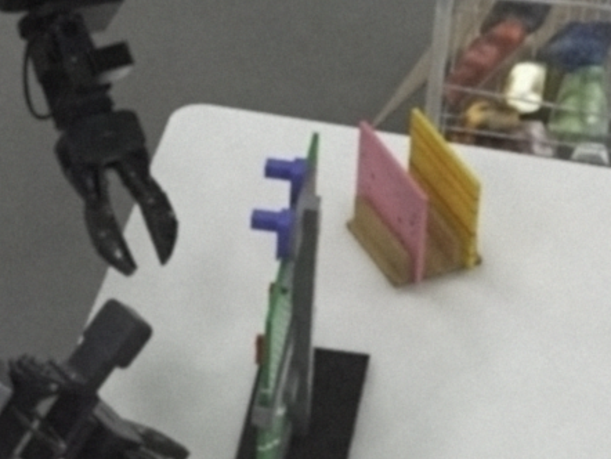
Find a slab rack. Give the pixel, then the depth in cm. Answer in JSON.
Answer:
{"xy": [362, 221], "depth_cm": 391.0}

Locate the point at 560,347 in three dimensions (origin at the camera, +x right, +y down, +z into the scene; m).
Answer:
(0.275, 0.127, 3.788)

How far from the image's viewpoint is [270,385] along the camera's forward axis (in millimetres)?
3424

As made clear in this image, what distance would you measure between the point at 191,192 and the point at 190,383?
329 mm

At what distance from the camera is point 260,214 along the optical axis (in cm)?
342.7

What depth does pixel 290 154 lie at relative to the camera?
4038 millimetres

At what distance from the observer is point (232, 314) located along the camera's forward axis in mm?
3809

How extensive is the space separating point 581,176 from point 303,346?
1.939ft

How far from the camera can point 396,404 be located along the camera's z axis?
3705mm

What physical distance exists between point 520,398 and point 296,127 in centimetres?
52.3

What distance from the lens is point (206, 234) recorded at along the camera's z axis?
391.6 centimetres

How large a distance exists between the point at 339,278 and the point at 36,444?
75.3 centimetres

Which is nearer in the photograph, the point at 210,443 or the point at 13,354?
the point at 210,443

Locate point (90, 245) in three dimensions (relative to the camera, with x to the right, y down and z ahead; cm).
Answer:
(-31.1, 2.3, 508.0)

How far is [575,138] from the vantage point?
15.151 feet

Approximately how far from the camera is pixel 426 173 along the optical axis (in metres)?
3.904

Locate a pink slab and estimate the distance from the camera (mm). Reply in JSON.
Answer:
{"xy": [380, 163], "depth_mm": 3849}
